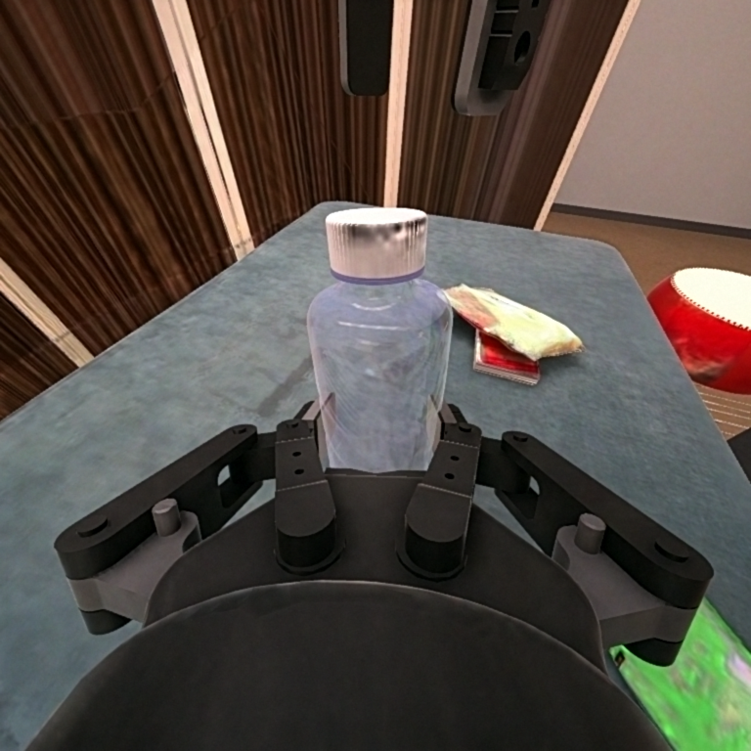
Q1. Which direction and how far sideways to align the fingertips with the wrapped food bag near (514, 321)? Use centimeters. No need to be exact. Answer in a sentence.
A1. Measured left/right from the fingertips, the wrapped food bag near (514, 321) sits 16 cm to the right.

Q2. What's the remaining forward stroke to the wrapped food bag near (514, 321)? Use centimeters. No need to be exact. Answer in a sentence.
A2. Projected onto the approach axis, the distance from the fingertips to the wrapped food bag near (514, 321) comes to 22 cm.

